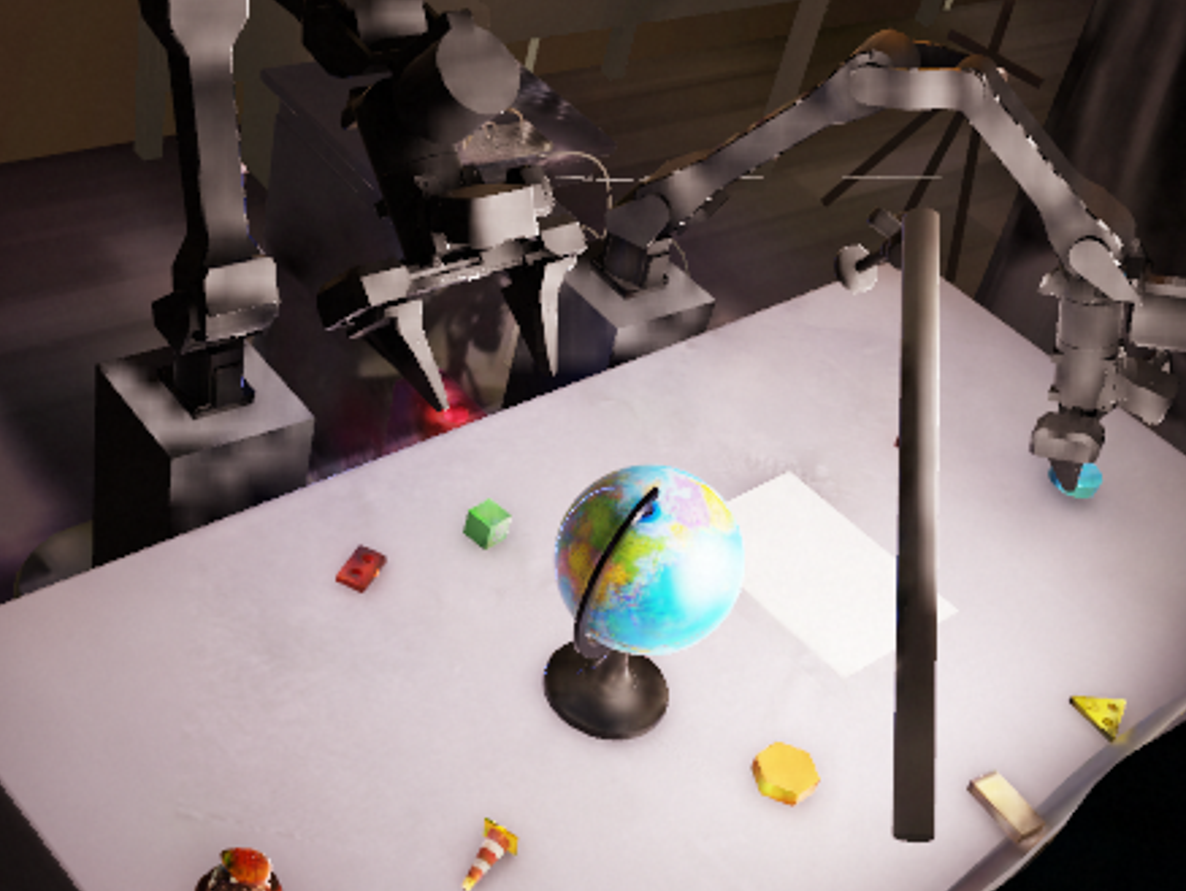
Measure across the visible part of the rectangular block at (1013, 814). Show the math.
True size ~ 6.1 cm
Opposite edges: (979, 777), (1033, 836)
Apparent size = sqrt((1033 - 979)**2 + (836 - 777)**2) = 80 px
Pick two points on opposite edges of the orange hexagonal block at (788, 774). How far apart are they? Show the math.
True size ~ 5.2 cm
Opposite edges: (753, 760), (817, 786)
Apparent size = sqrt((817 - 753)**2 + (786 - 760)**2) = 69 px
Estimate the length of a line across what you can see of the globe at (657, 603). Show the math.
True size ~ 12.2 cm
Opposite edges: (560, 595), (730, 610)
Apparent size = sqrt((730 - 560)**2 + (610 - 595)**2) = 171 px
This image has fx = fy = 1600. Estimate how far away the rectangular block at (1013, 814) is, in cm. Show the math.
Depth = focal length * true size / apparent size = 1600 * 6.1 / 80 = 122.0 cm
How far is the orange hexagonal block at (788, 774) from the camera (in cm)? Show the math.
Depth = focal length * true size / apparent size = 1600 * 5.2 / 69 = 120.6 cm
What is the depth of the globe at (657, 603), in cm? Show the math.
Depth = focal length * true size / apparent size = 1600 * 12.2 / 171 = 114.2 cm
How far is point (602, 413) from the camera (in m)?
1.526
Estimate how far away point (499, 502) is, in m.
1.400
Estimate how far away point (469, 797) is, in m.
1.158
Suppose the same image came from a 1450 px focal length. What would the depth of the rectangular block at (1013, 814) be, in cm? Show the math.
Depth = focal length * true size / apparent size = 1450 * 6.1 / 80 = 110.6 cm
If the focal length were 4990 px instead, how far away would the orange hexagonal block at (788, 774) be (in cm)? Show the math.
Depth = focal length * true size / apparent size = 4990 * 5.2 / 69 = 376.1 cm
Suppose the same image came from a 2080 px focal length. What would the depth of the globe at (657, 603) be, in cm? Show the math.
Depth = focal length * true size / apparent size = 2080 * 12.2 / 171 = 148.4 cm
